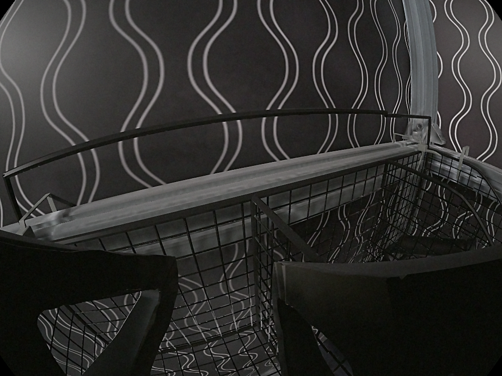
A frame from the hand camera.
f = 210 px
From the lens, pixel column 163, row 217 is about 7.7 centimeters away.
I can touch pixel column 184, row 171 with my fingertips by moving 2.7 centimeters left, 4.1 centimeters up and 4.3 centimeters forward.
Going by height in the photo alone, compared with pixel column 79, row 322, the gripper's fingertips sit higher.
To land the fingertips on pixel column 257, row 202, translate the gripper 1.3 centimeters right, 2.7 centimeters up and 1.7 centimeters forward.
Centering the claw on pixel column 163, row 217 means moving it 2.4 centimeters left and 2.2 centimeters up.
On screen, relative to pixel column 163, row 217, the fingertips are lower.
